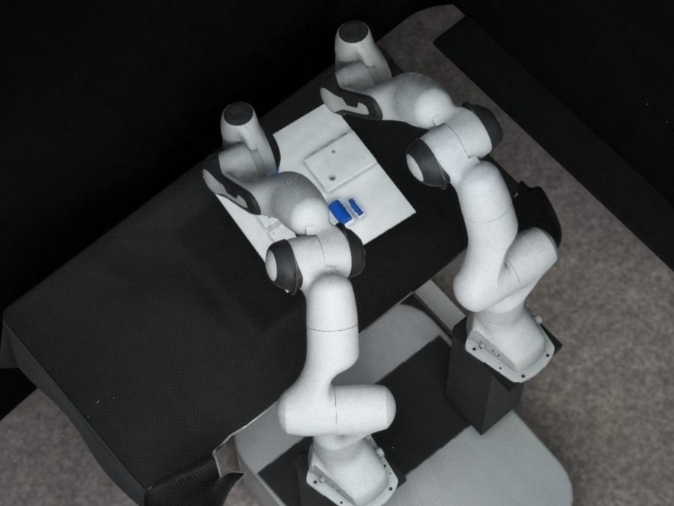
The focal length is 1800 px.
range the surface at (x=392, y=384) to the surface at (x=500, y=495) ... 0.4 m
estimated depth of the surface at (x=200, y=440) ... 4.2 m
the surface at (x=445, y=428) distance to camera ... 4.7 m
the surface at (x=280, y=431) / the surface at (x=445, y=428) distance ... 0.4 m
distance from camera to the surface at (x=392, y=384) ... 4.8 m
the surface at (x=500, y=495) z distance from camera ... 4.7 m
